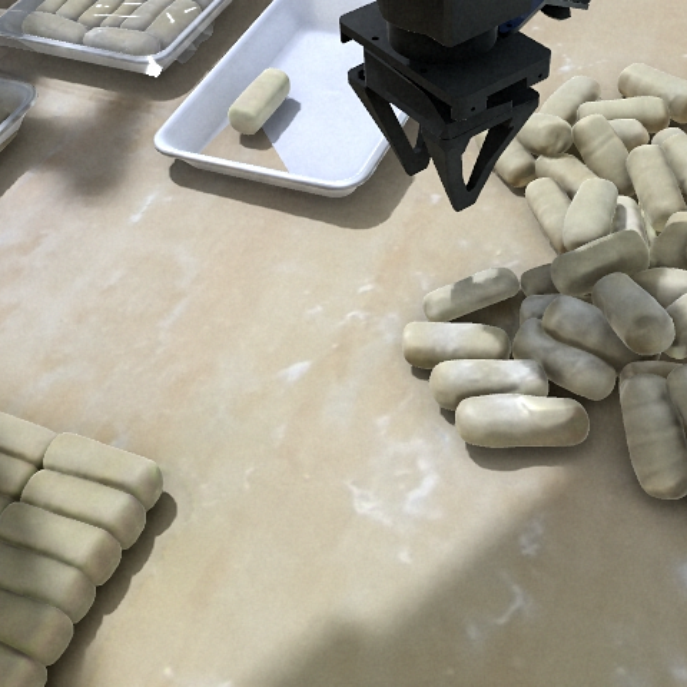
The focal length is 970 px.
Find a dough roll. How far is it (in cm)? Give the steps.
Location: (457, 298)
Edges: (423, 312), (516, 276)
Size in the image = sqrt((516 - 423)**2 + (312 - 276)**2) = 100 px
Physical size ~ 6.2 cm
Distance from the camera = focal length * physical size / size in the image = 970 * 6.2 / 100 = 60.1 cm
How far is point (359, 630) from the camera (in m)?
0.474
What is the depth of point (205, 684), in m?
0.460
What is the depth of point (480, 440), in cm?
52.6
